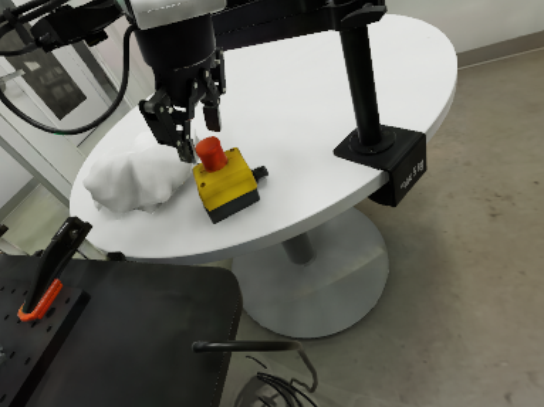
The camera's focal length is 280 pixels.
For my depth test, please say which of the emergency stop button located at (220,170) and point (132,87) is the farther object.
point (132,87)
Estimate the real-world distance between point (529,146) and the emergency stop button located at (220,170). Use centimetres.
approximately 131.9cm
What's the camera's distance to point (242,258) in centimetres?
approximately 123.5cm
